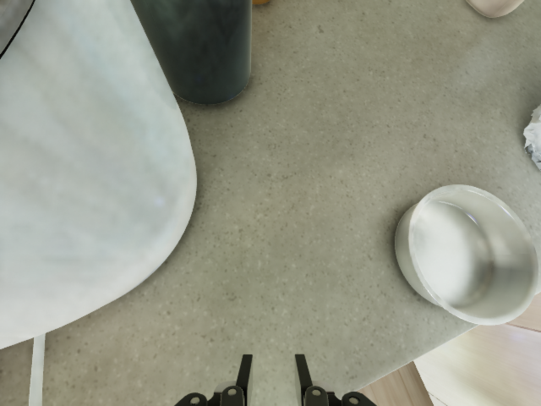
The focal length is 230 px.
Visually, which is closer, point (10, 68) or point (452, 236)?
point (10, 68)

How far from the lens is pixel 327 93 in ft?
1.002

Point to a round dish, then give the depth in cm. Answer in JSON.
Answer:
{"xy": [461, 243], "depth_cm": 26.8}

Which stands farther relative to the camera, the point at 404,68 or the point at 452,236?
the point at 404,68

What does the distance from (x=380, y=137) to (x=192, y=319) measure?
0.307 m

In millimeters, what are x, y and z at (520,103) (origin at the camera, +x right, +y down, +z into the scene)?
(369, -147, 335)

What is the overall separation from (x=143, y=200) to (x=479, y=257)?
351 mm

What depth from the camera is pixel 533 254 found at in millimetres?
231

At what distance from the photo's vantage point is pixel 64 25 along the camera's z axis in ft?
0.207

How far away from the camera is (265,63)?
1.011ft

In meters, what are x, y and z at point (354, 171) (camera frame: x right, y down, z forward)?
(0.104, -0.039, 0.280)

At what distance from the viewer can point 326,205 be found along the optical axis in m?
0.265

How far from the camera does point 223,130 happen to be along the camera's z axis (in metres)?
0.276

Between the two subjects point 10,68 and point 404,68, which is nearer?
point 10,68

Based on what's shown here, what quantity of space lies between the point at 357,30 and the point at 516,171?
29.7 cm

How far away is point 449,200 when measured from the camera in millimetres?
272

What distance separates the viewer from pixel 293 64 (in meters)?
0.312

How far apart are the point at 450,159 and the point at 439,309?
0.188 m
